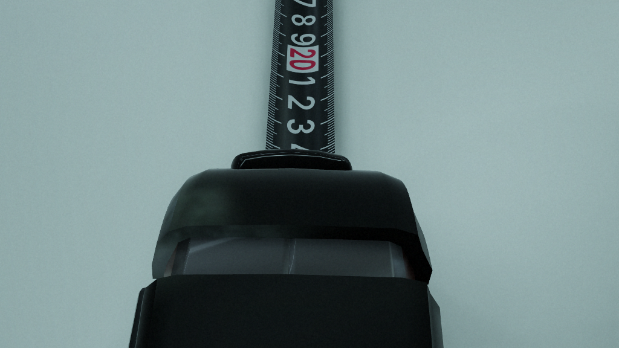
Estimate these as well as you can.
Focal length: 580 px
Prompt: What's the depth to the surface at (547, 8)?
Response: 234 millimetres

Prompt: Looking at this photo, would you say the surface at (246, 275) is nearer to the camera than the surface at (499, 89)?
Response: yep

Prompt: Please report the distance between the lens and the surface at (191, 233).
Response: 84 millimetres

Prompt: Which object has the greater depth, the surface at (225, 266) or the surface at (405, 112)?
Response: the surface at (405, 112)

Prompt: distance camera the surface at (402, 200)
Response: 90 millimetres

